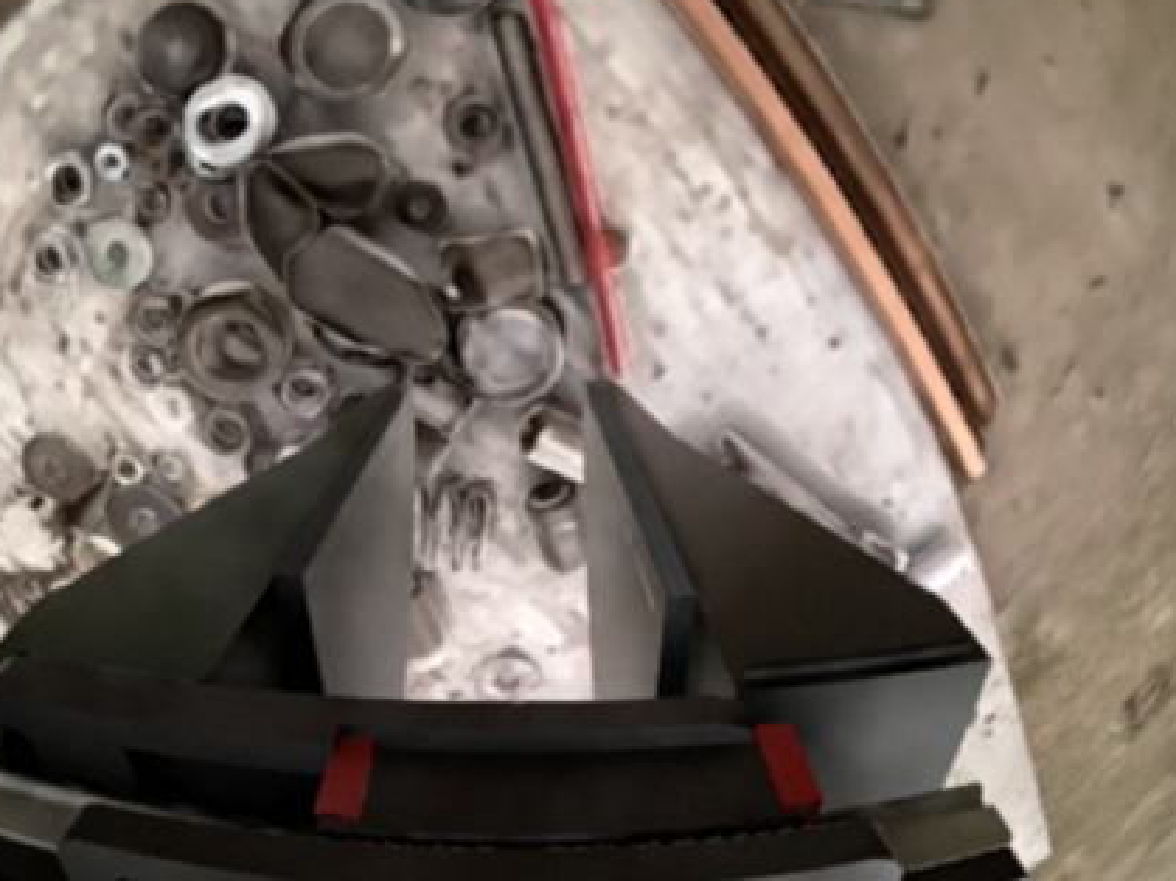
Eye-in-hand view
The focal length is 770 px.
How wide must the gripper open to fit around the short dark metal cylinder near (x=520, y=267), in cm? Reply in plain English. To grasp the short dark metal cylinder near (x=520, y=267), the gripper must open about 2.0 centimeters.
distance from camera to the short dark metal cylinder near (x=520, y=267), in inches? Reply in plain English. The camera sees the short dark metal cylinder near (x=520, y=267) at a depth of 6.1 inches.
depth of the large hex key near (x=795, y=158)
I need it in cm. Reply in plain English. The z-distance from the camera to the large hex key near (x=795, y=158) is 15.5 centimeters.
